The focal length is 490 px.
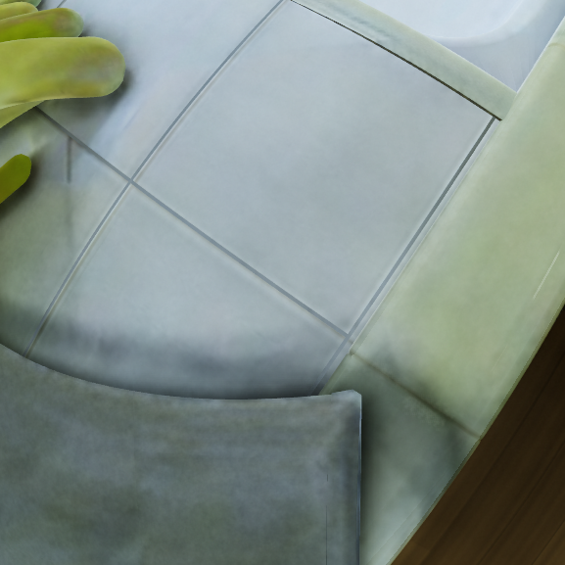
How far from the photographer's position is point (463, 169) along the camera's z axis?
17.4 centimetres

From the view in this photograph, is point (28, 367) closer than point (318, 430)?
No

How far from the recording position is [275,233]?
181mm

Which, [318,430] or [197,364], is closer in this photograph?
[318,430]

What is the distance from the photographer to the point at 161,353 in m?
0.18

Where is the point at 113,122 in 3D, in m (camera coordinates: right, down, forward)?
(-0.075, -0.068, 0.196)

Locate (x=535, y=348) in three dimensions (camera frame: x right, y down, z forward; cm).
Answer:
(8.7, 2.3, 15.2)

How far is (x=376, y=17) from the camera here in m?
0.19

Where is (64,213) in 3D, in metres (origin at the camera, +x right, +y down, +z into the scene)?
(-0.094, -0.028, 0.195)

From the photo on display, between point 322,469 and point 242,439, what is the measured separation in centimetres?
3.0

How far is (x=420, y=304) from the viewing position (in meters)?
0.16

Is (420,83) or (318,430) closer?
(318,430)

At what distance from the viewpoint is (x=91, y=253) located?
0.624 ft

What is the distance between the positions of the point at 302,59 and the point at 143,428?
0.16 m

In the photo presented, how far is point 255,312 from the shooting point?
0.584 ft

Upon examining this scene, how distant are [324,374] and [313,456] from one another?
3.0 centimetres

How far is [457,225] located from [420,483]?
9.2 centimetres

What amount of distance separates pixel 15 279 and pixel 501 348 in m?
0.20

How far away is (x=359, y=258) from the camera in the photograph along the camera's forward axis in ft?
0.57

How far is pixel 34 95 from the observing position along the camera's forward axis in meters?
0.17

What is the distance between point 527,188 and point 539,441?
3.420ft
